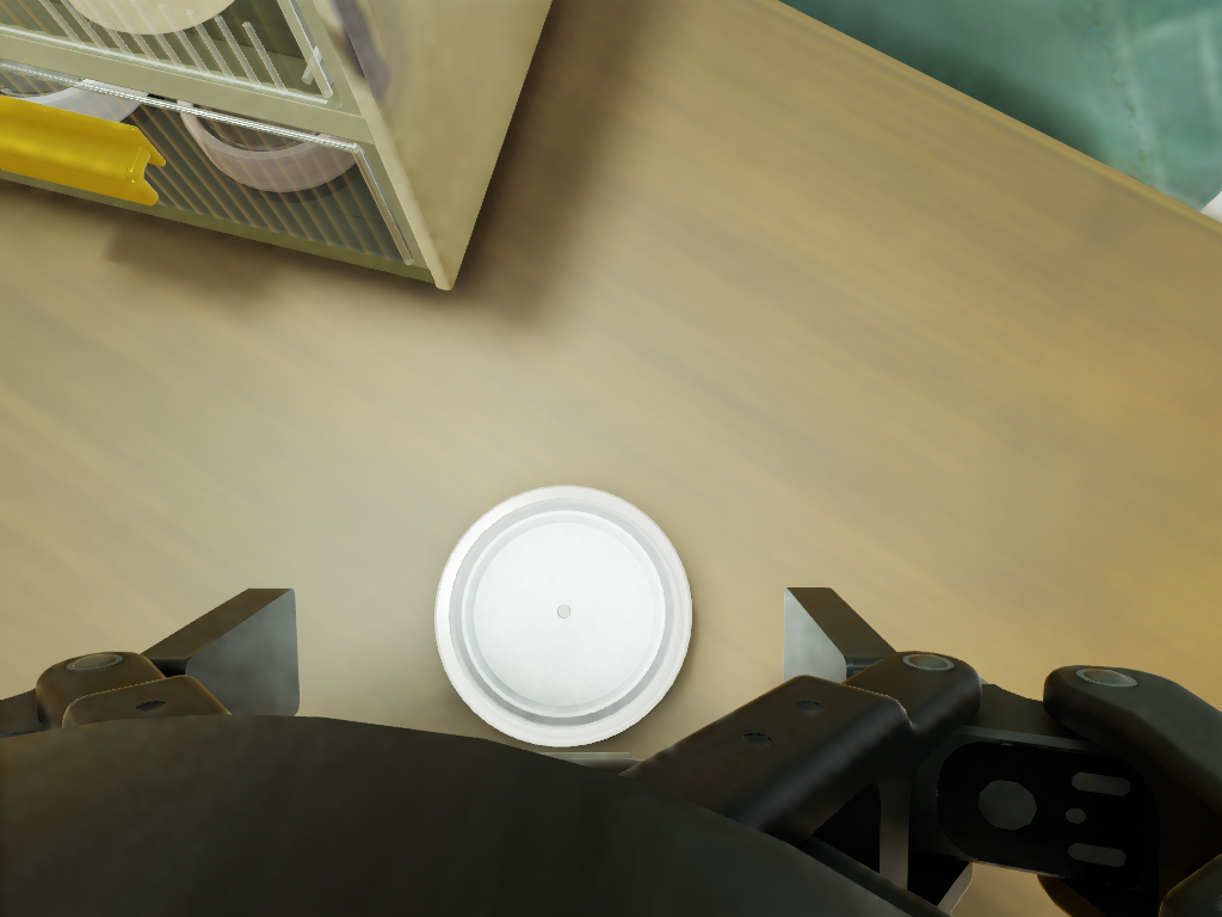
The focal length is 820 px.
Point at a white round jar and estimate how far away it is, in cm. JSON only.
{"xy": [524, 604], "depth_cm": 23.1}
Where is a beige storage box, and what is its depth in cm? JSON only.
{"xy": [407, 91], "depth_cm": 19.7}
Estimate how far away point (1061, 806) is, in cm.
8.9
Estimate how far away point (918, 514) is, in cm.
26.1
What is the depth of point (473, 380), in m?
0.272
